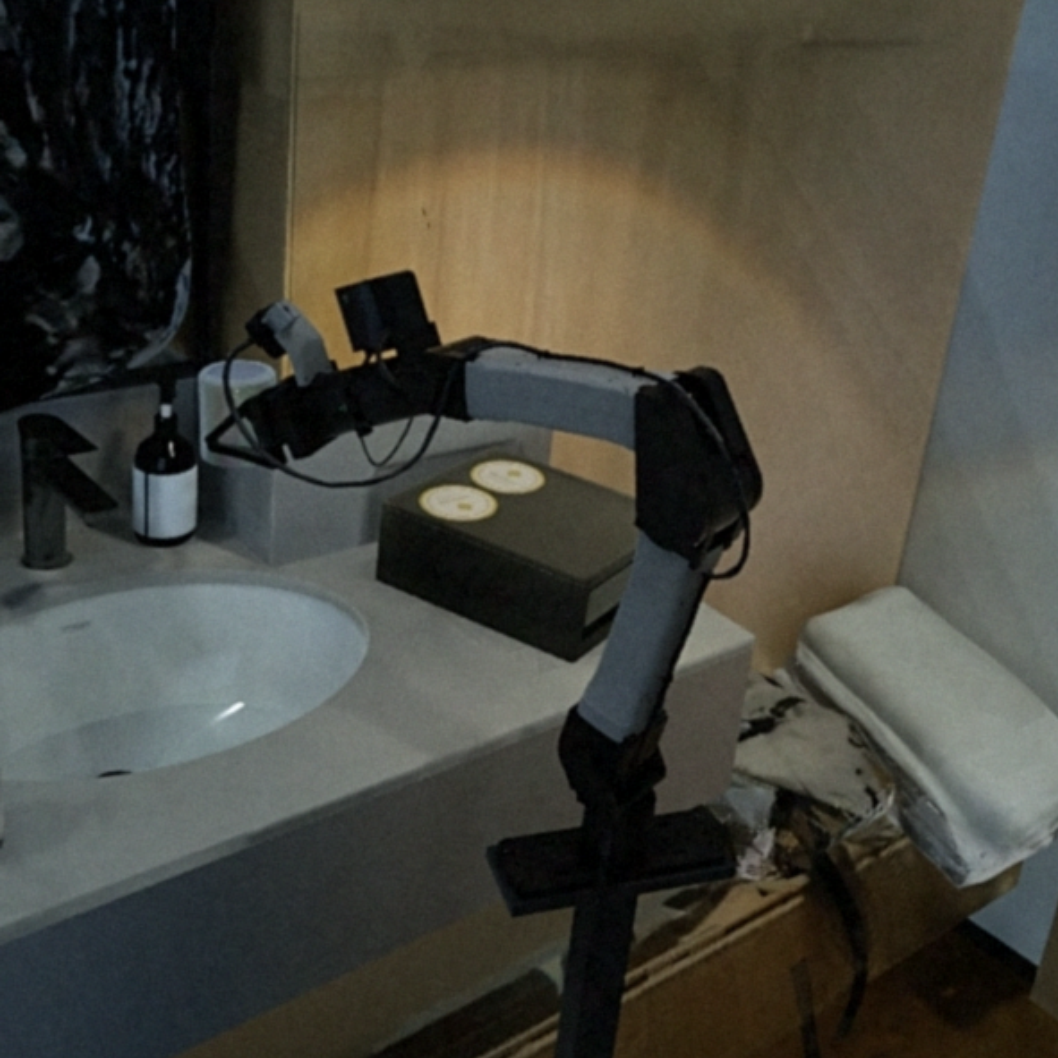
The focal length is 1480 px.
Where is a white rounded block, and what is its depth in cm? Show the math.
Location: (921, 709)
Opposite edges: (820, 615), (1048, 843)
Apparent size = √((1048 − 820)² + (843 − 615)²) = 322 px
Physical size ≈ 45.3 cm
Distance from the camera = focal length × physical size ÷ apparent size = 1480 × 45.3 ÷ 322 = 208.2 cm
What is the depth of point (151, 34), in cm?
135.8
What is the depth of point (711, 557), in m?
1.171
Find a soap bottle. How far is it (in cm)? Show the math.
Location: (169, 475)
Opposite edges: (164, 405), (164, 547)
Apparent size = 547 − 405 = 142 px
Physical size ≈ 15.3 cm
Distance from the camera = focal length × physical size ÷ apparent size = 1480 × 15.3 ÷ 142 = 159.5 cm
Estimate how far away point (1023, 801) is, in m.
1.965
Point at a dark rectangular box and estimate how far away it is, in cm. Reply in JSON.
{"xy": [545, 597], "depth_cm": 143.8}
